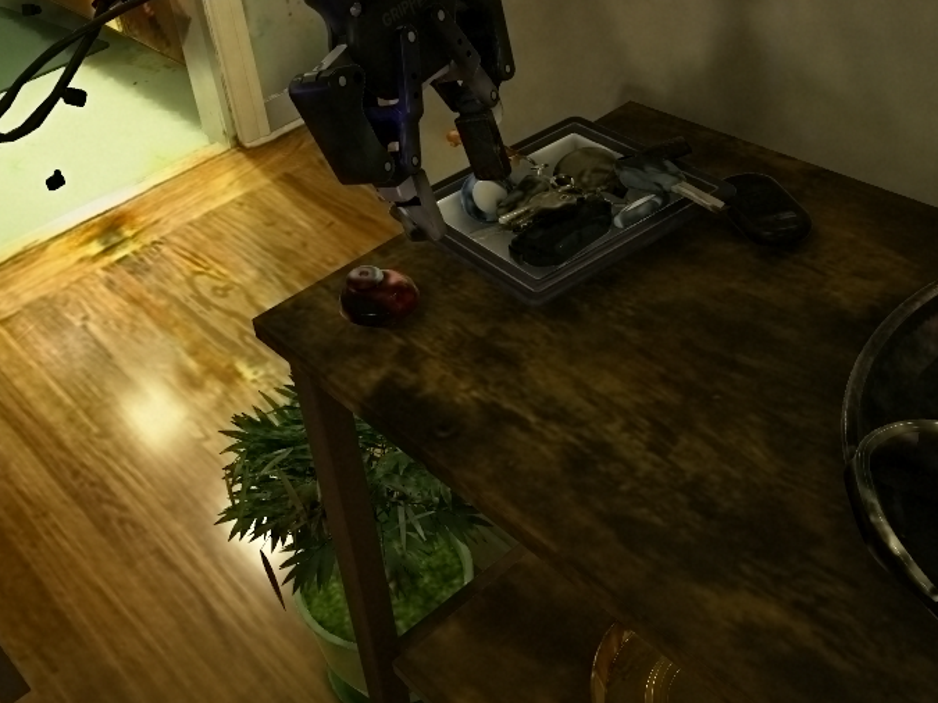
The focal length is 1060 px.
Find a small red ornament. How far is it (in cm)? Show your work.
Position in the image: (366, 284)
Edges: (341, 290), (416, 305)
Span in the image = √((416 - 341)² + (305 - 290)²) = 76 px
True span ≈ 4.5 cm
Depth = focal length × true span / span in the image = 1060 × 4.5 / 76 = 62.8 cm
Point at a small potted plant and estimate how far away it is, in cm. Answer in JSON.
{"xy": [291, 456], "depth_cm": 100.9}
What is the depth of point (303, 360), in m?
0.612
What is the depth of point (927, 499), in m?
0.451
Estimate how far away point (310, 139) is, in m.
2.424
